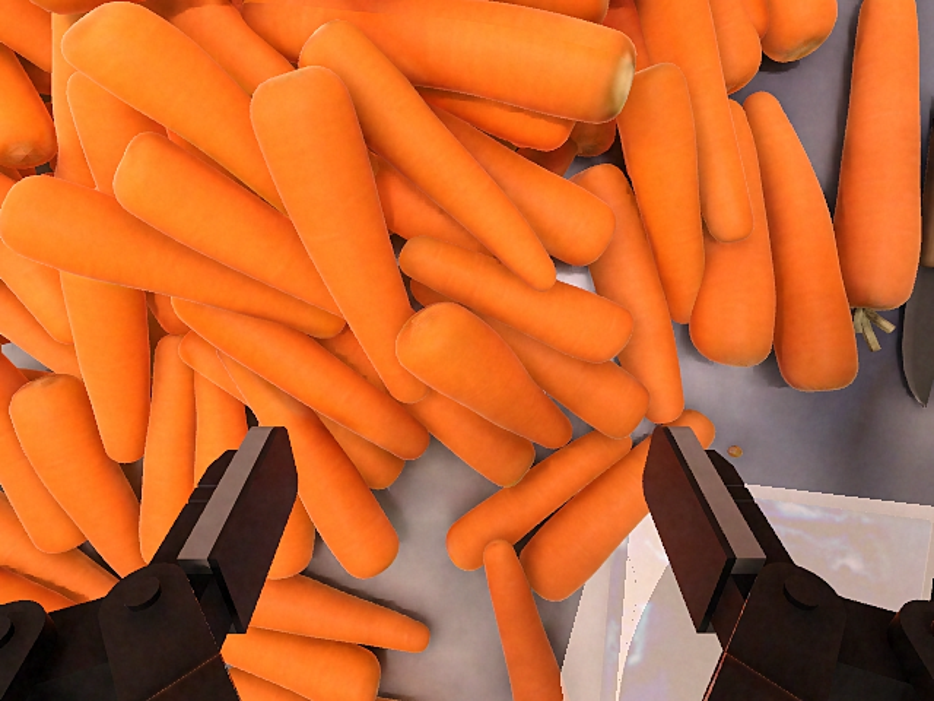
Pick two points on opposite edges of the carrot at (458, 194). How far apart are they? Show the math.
Real size ≈ 16.9 cm
Opposite edges: (316, 30), (542, 291)
Size in the image = sqrt((542 - 316)^2 + (291 - 30)^2) = 345 px
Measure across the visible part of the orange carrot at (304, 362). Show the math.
Real size ≈ 3.6 cm
Opposite edges: (286, 392), (317, 343)
Size in the image = sqrt((317 - 286)^2 + (392 - 343)^2) = 58 px
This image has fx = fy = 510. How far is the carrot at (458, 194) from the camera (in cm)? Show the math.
Distance from the camera = focal length * real size / size in the image = 510 * 16.9 / 345 = 25.0 cm
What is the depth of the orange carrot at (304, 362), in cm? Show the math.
Distance from the camera = focal length * real size / size in the image = 510 * 3.6 / 58 = 31.7 cm
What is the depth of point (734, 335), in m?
0.300
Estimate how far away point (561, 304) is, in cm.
29.9
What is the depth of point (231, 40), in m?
0.253
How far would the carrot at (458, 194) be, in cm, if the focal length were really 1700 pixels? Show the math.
Distance from the camera = focal length * real size / size in the image = 1700 * 16.9 / 345 = 83.3 cm
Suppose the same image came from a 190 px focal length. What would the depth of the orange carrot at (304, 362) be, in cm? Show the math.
Distance from the camera = focal length * real size / size in the image = 190 * 3.6 / 58 = 11.8 cm
